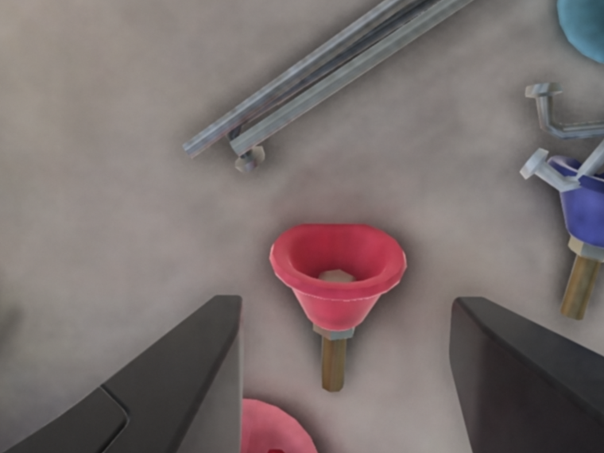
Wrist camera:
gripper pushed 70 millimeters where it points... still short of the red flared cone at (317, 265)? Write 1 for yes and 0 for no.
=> 0
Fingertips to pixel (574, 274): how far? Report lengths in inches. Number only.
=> 1.9
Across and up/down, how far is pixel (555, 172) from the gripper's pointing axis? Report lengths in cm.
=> 3.6 to the right, then 1.8 up
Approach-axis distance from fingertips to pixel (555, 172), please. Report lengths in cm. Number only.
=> 2.1
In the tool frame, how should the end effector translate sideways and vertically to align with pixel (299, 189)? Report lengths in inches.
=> 0.2 to the left, then 0.4 up
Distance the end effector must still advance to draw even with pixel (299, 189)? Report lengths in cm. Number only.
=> 3.2
